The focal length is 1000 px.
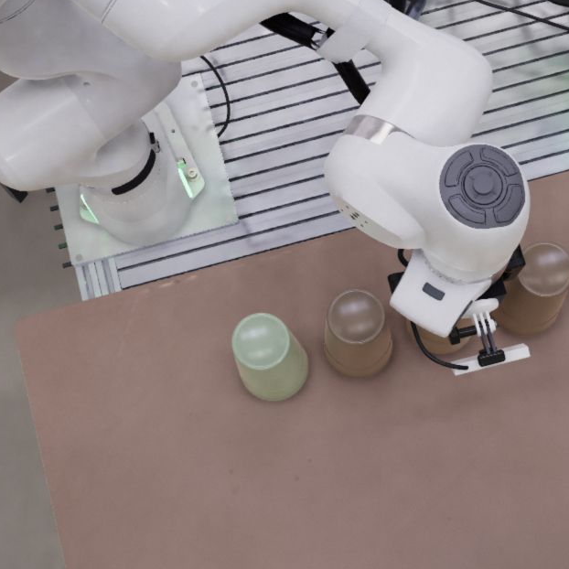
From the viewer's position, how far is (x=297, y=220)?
147.6 cm

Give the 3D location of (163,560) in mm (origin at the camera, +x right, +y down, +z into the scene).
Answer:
(-151, 342, 1231)

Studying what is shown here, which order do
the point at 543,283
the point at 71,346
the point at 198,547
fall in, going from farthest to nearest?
the point at 71,346 > the point at 198,547 > the point at 543,283

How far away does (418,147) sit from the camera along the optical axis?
0.817m

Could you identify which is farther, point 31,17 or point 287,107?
point 287,107

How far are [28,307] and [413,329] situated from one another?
1.490m

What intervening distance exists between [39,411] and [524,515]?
2.061 feet

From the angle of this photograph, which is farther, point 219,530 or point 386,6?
point 219,530

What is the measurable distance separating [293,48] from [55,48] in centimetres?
59.1

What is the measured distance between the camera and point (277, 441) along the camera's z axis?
125.7 centimetres

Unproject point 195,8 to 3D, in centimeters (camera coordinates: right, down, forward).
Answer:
(-6.8, -21.0, 77.9)

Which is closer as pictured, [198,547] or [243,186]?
[198,547]

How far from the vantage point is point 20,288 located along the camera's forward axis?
2.284 meters

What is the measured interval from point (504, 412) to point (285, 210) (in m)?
0.452

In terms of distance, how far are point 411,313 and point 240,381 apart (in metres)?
0.412

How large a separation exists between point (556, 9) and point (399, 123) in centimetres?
81.3

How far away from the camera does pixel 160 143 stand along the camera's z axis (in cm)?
140.6

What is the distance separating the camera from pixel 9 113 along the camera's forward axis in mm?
1112

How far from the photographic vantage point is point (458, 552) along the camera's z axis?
1203mm

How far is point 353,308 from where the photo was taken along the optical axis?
1.129m

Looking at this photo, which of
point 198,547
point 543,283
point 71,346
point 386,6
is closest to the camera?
point 386,6

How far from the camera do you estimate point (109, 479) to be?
1.263 m

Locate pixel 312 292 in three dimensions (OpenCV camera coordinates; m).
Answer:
(0.036, 0.010, 1.304)
